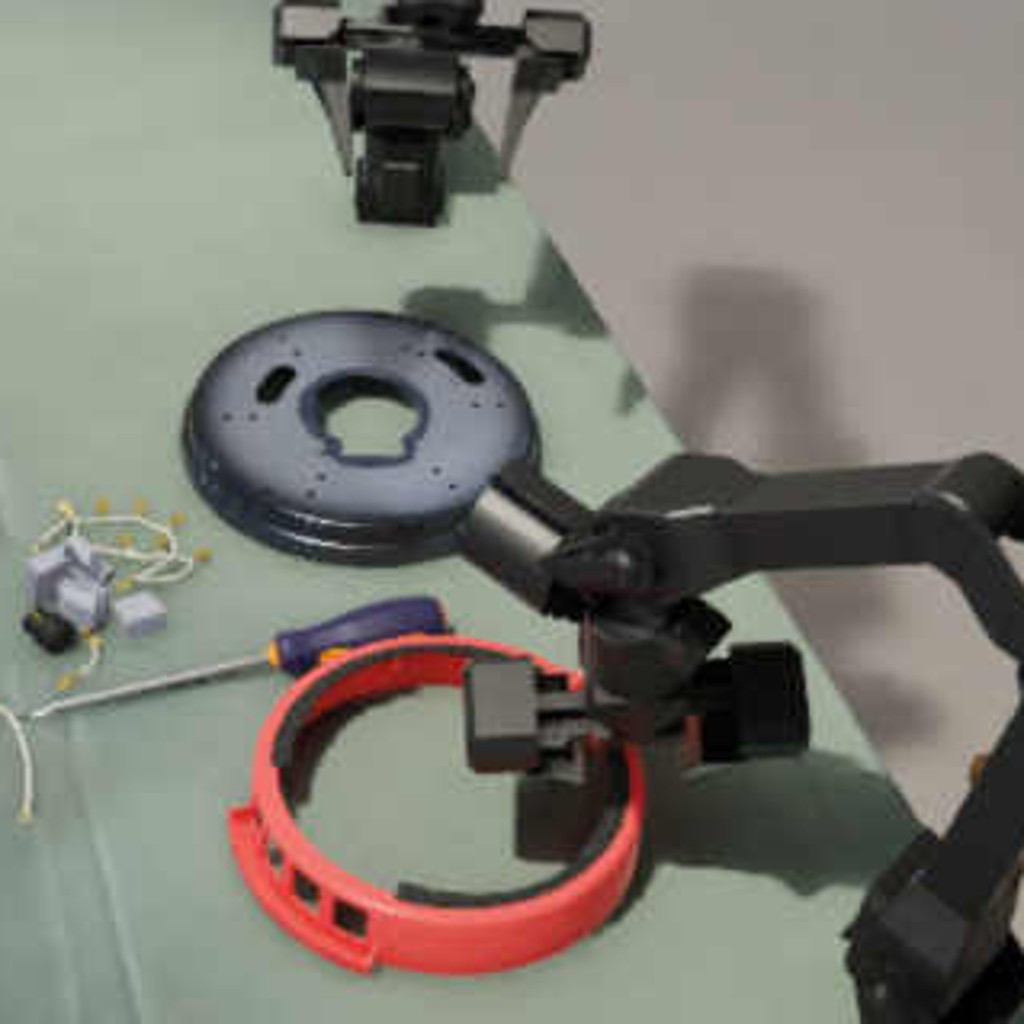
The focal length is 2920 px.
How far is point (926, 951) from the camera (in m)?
1.439
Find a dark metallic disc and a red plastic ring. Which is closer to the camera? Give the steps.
Dark metallic disc: at (357, 521), depth: about 183.8 cm
Red plastic ring: at (476, 922), depth: about 157.2 cm
Depths: 157.2 < 183.8
Closer: red plastic ring
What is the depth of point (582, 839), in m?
1.681
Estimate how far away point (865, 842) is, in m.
1.698
